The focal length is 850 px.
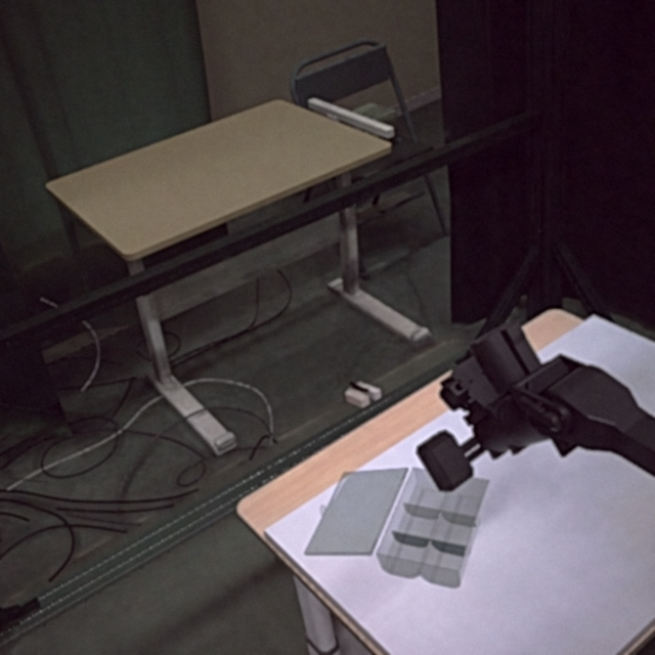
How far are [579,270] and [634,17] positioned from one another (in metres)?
0.709

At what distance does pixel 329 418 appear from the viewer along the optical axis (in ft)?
8.280

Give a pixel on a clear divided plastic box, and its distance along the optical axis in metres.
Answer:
[391,504], 1.302 metres

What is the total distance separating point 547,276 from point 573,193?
0.916 feet

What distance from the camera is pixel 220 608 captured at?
2010 millimetres

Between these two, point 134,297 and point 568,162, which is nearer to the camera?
point 134,297

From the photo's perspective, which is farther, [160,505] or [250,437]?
[250,437]

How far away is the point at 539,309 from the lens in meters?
2.681

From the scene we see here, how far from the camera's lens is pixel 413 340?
2.725 meters

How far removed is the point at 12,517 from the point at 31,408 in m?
0.316

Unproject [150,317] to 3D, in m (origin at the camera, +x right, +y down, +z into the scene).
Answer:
(-0.524, -0.029, 2.533)

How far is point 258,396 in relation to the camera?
2.658 metres

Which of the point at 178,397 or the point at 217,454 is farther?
the point at 178,397

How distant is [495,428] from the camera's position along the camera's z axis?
3.074ft

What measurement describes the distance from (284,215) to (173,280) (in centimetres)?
31.2

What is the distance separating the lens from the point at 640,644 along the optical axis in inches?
43.97

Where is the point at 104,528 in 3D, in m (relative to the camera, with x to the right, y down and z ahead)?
(-0.592, 0.535, 2.270)

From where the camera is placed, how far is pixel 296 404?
2.598 meters
